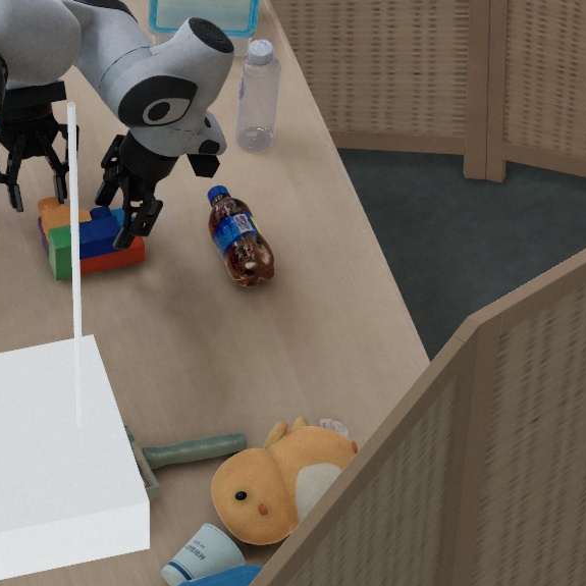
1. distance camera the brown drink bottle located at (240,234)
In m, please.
4.67
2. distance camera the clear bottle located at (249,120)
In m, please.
4.80
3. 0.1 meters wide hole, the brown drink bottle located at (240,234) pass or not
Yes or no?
Yes.
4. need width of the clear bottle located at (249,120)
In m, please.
0.05
